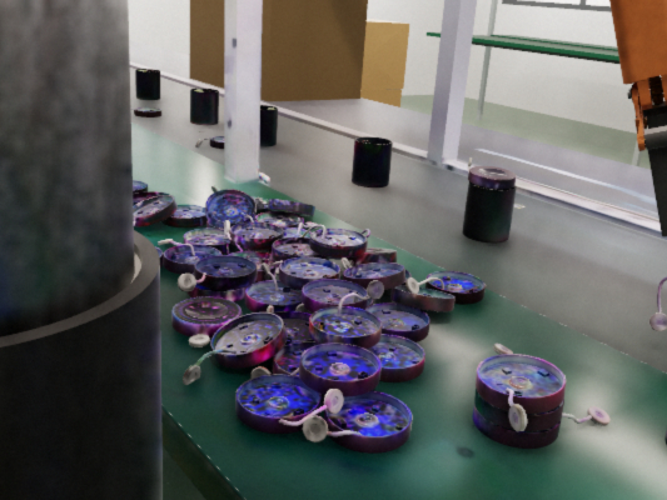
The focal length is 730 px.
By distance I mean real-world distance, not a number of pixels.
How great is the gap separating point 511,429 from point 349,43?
1670 millimetres

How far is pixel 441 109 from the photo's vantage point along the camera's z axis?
1.333m

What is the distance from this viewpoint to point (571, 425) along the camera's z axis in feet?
1.746

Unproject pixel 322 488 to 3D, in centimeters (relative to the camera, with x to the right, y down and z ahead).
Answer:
(-0.7, 14.5, 44.6)

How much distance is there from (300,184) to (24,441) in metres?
0.949

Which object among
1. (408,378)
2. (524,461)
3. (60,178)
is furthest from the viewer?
(408,378)

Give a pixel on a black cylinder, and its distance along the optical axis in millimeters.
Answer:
(377, 175), 1170 millimeters

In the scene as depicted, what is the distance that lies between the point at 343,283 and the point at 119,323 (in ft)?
1.477

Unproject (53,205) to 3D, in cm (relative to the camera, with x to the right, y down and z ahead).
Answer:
(-8.9, -1.4, 23.2)

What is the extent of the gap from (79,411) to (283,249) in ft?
1.788

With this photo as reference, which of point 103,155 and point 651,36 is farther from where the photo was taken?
point 651,36

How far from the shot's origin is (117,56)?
9.80 inches

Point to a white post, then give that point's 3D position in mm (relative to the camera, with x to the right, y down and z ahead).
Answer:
(245, 133), at (-131, -175, 1097)

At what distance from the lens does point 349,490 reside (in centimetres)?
44.6

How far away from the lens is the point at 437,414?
0.534m

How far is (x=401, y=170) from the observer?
1.310 m

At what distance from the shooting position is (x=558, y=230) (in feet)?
3.364

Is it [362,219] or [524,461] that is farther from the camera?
[362,219]

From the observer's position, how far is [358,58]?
2.059m
